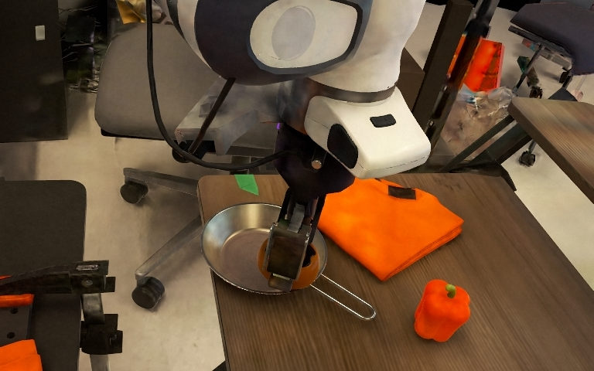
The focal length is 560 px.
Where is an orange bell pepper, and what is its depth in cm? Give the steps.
Location: (442, 319)
Opposite edges: (419, 303), (465, 322)
Span in the image = √((465 - 419)² + (322 - 303)²) = 50 px
Physical span ≈ 5.1 cm
Depth = focal length × physical span / span in the image = 560 × 5.1 / 50 = 57.1 cm
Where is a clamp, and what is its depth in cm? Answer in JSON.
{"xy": [90, 283], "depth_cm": 50.0}
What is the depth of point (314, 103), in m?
0.401
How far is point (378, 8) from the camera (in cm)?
35.5
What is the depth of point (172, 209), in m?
1.638
